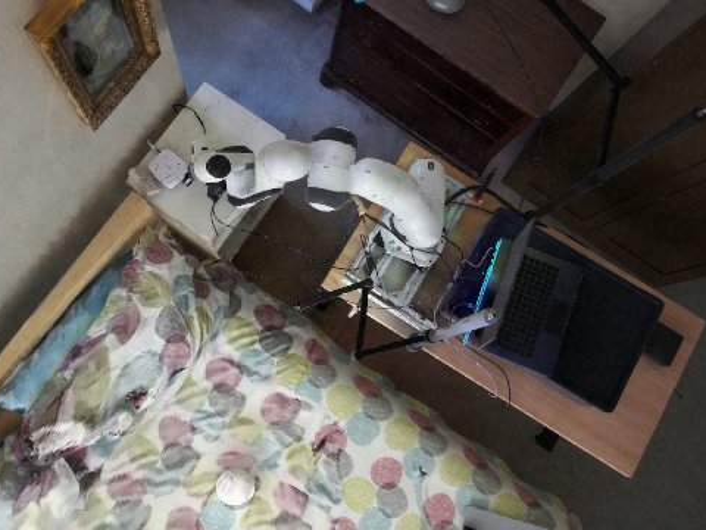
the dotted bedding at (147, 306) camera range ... 2.1 metres
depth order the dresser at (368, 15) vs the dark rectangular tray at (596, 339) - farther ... the dresser
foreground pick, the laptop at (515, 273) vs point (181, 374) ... the laptop at (515, 273)
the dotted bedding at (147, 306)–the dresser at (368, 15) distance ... 1.3 metres
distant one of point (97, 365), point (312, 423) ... point (312, 423)
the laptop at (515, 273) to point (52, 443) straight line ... 1.5 metres
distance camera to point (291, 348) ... 2.4 metres
